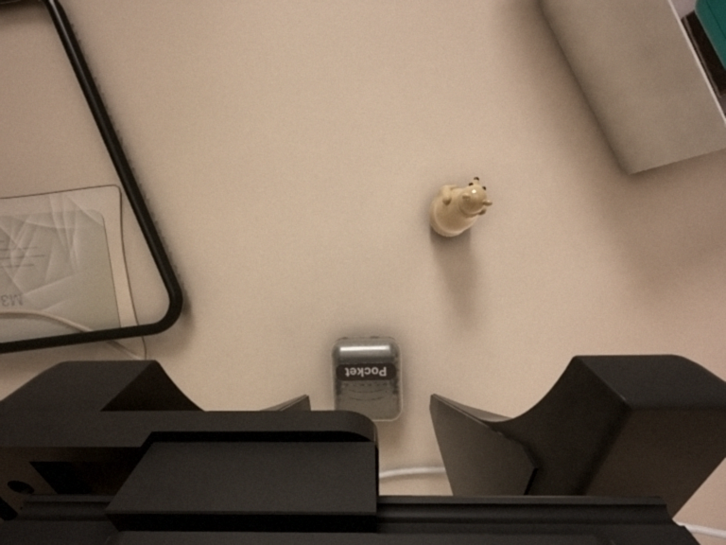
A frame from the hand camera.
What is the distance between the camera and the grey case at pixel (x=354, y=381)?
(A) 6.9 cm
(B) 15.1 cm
B

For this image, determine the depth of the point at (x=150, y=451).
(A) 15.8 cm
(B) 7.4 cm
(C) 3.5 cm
C

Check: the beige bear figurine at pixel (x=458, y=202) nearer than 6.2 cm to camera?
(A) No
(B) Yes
A

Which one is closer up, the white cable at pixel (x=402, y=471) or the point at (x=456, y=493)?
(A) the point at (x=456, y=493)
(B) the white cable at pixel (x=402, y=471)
A

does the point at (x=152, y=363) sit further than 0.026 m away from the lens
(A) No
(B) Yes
B

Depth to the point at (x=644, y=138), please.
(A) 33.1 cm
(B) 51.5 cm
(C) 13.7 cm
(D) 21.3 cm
C

